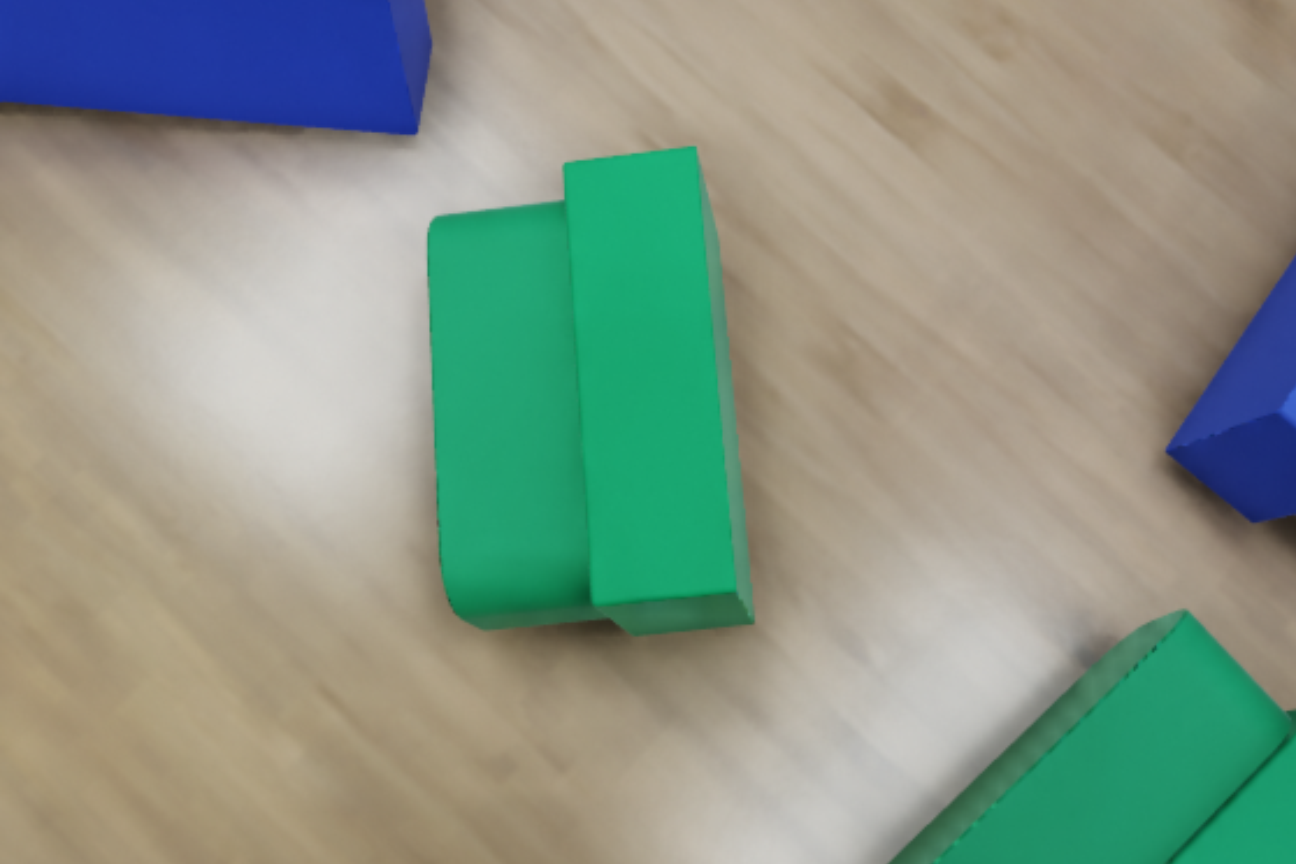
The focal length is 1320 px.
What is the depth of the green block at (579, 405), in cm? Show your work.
Physical span ~ 6.0 cm
Edges: (560, 200), (600, 619)
Apparent span = sqrt((600 - 560)**2 + (619 - 200)**2) = 421 px
Depth = focal length * physical span / apparent span = 1320 * 6.0 / 421 = 18.8 cm
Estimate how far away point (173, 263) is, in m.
0.209
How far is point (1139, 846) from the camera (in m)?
0.169
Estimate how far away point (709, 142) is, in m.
0.221
